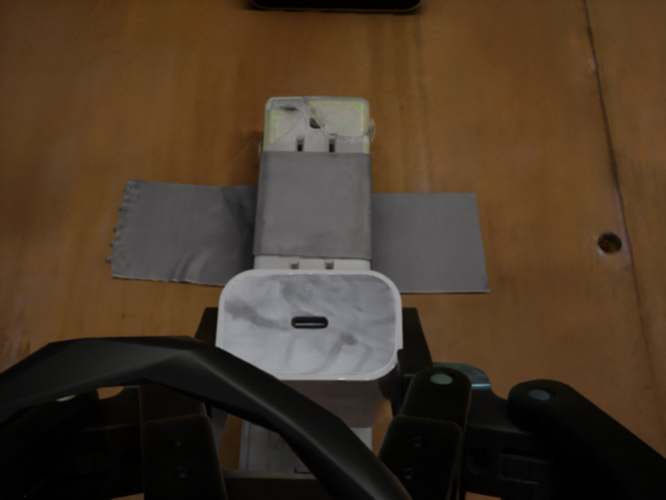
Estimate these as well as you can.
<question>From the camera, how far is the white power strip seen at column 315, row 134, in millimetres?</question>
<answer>317 millimetres.</answer>
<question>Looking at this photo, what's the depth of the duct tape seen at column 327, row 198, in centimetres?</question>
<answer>30.0 centimetres.</answer>
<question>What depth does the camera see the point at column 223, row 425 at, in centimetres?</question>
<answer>18.4 centimetres.</answer>
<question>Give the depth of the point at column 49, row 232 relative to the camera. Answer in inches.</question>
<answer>12.9 inches.</answer>
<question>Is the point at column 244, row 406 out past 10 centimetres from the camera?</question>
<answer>No.</answer>
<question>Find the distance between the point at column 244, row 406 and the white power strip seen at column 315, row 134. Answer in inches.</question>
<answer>10.1 inches.</answer>
